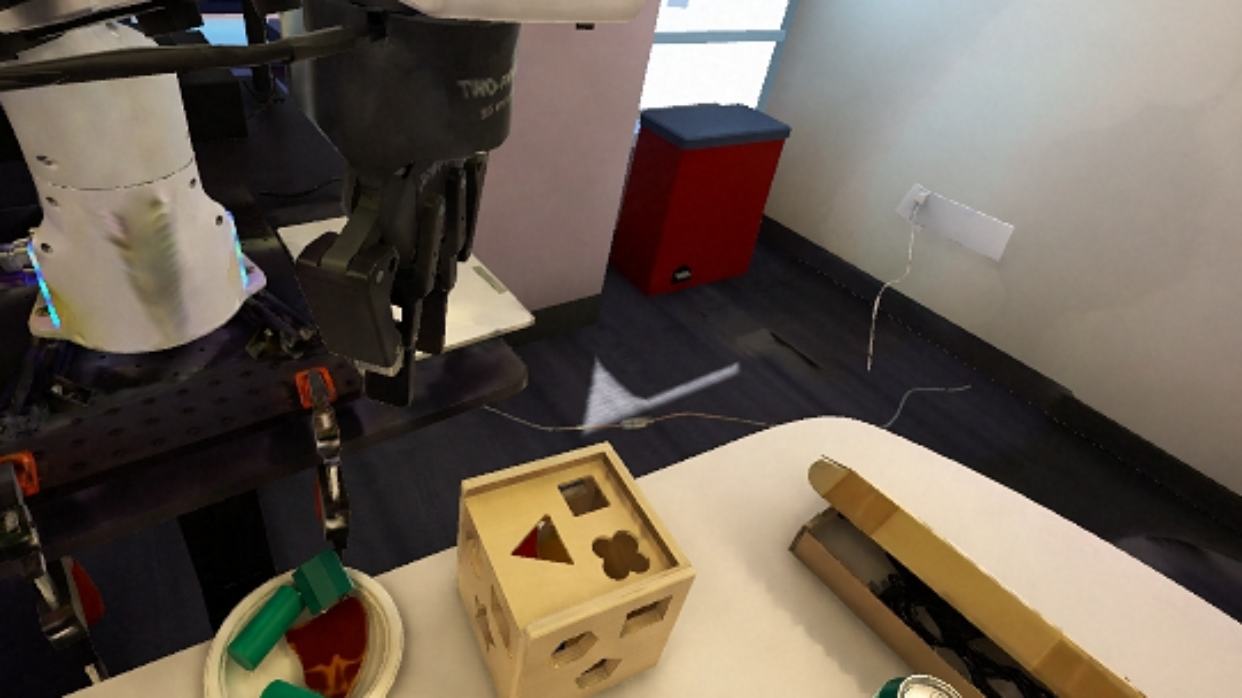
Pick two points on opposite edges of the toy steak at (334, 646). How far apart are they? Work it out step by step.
Real span ~ 6.9 cm
Opposite edges: (319, 615), (355, 687)
Span in the image = sqrt((355 - 319)**2 + (687 - 615)**2) = 80 px
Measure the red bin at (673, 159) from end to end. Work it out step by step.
Real span ~ 69.7 cm
Opposite edges: (679, 288), (719, 105)
Span in the image = sqrt((719 - 679)**2 + (288 - 105)**2) = 187 px
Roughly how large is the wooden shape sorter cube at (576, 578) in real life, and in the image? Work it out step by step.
Real span ~ 19.4 cm
Opposite edges: (534, 461), (615, 684)
Span in the image = sqrt((615 - 534)**2 + (684 - 461)**2) = 237 px
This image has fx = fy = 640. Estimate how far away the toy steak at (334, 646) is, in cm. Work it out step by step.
Depth = focal length * real span / span in the image = 640 * 6.9 / 80 = 55.2 cm
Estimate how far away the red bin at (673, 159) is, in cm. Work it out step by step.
Depth = focal length * real span / span in the image = 640 * 69.7 / 187 = 238.5 cm
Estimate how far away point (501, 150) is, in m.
1.658
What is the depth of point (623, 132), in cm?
184.2
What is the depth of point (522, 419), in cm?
183.4
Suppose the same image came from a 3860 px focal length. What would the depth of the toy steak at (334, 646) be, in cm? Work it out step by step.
Depth = focal length * real span / span in the image = 3860 * 6.9 / 80 = 332.9 cm
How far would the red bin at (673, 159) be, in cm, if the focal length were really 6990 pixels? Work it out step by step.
Depth = focal length * real span / span in the image = 6990 * 69.7 / 187 = 2605.4 cm
